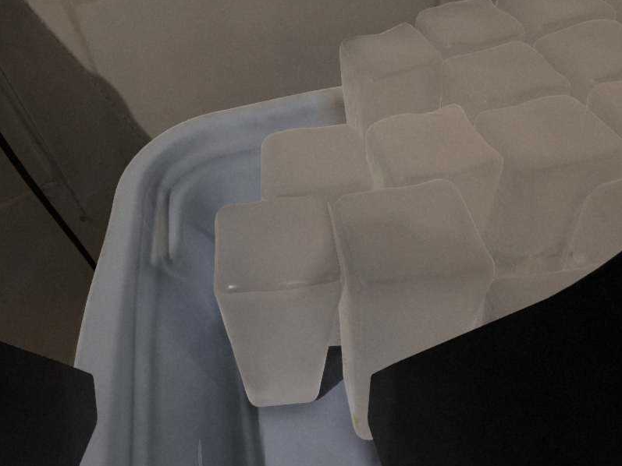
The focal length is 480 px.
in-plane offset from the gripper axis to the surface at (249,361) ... right: 4 mm; down: 46 mm
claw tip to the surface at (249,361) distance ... 91 mm
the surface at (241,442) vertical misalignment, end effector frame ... down: 112 mm
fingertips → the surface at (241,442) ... 155 mm
